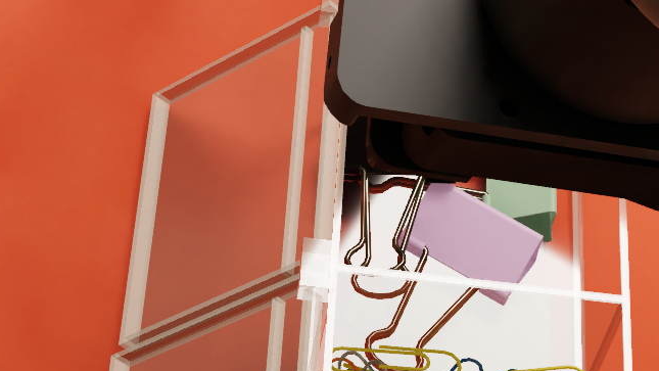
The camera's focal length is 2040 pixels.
What's the camera depth reading for the spot at pixel [53, 109]?
Answer:
52.9 cm from the camera.
Estimate, in the real 3D scene, the distance from the spot at pixel [14, 8] to the spot at pixel [79, 196].
Answer:
About 6.3 cm.
Is the separation between the spot at pixel [637, 281] and the camera under 100 cm?
Answer:
Yes
Is the gap between the camera and the spot at pixel [84, 341] smaller than 100 cm?
Answer:
Yes
